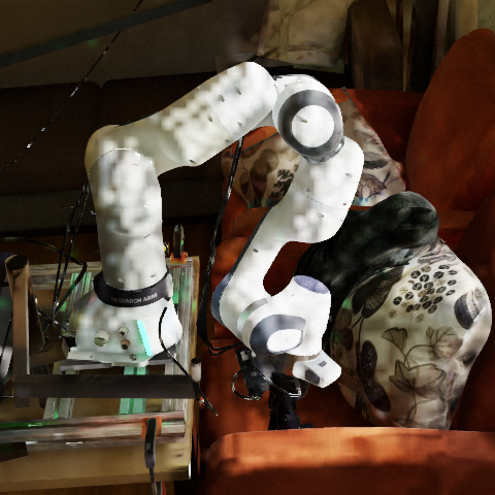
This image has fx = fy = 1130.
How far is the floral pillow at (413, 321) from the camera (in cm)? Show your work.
Physical span ≈ 39.6 cm
Edge pixels: (371, 422), (446, 245)
Span in the image = √((446 - 371)² + (422 - 245)²) = 192 px
Distance = focal length × physical span / span in the image = 1130 × 39.6 / 192 = 233.1 cm
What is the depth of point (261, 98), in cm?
184.2
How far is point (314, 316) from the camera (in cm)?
203.0
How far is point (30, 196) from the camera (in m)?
3.518
